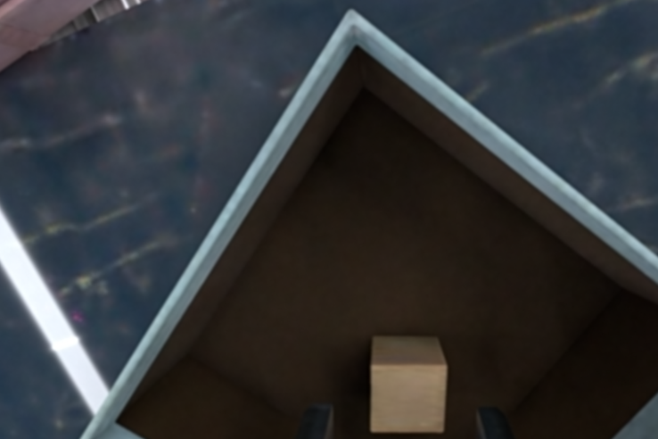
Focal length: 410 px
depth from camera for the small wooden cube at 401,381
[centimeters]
about 16.1 centimeters
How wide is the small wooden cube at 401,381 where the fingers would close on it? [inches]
about 1.1 inches
